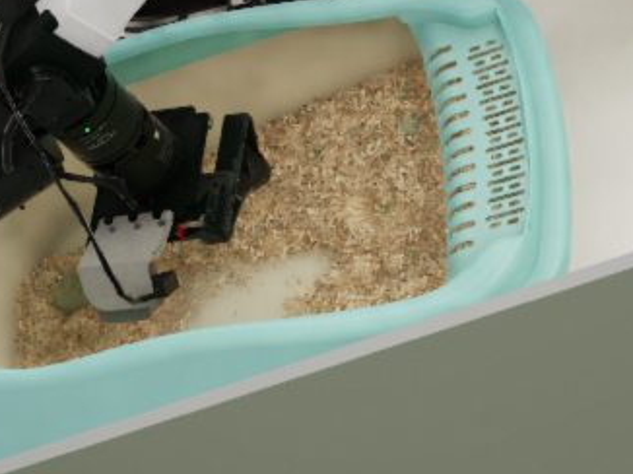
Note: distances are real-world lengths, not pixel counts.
What is the direct line distance between point (439, 447) and point (350, 175)?
1.23 metres

Depth of point (350, 175) from the viewer?
2.01 metres

How much distance separates the camera from point (562, 6)?
2.05 metres

What's the distance to point (618, 360) from the camera position?
0.76 metres

How much farther from the viewer is point (160, 8) than point (373, 424)?
1.43 metres

Work out how far point (167, 173) is from the camera's viewpoint.
1.93 metres

